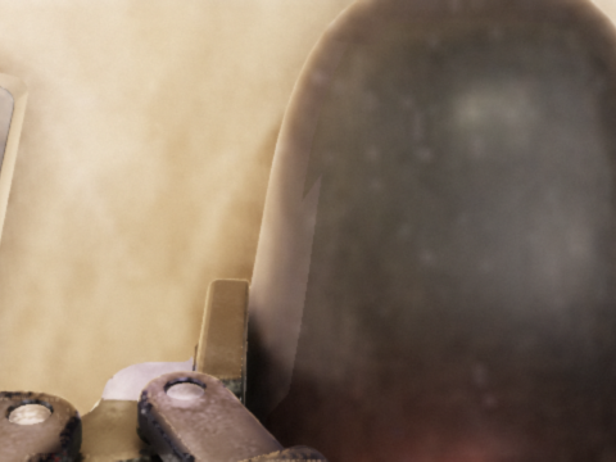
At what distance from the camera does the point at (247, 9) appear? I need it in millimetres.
161 mm, roughly.
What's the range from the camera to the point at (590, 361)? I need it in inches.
Roughly 5.1 in from the viewpoint.
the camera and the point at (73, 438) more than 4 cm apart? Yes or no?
yes
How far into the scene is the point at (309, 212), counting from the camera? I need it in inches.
About 5.2 in from the camera.
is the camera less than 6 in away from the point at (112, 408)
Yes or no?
yes
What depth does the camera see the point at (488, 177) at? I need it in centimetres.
The camera is 12.6 cm from the point at (488, 177).
